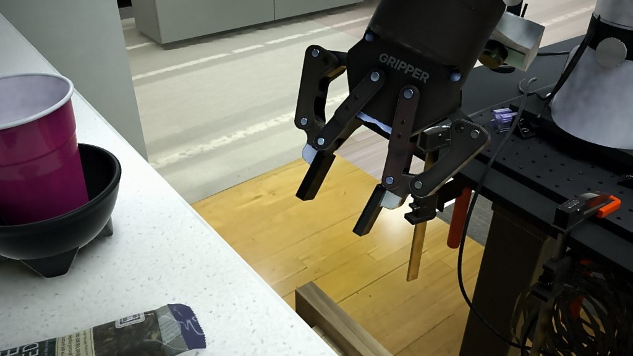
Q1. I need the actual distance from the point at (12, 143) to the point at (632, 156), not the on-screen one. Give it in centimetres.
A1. roughly 63.9 centimeters

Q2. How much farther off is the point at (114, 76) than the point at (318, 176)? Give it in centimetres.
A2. roughly 127.6 centimeters

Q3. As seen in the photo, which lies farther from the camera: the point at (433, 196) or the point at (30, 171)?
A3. the point at (433, 196)

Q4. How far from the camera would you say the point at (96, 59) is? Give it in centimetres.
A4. roughly 159.3 centimeters

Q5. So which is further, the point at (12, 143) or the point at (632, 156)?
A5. the point at (632, 156)

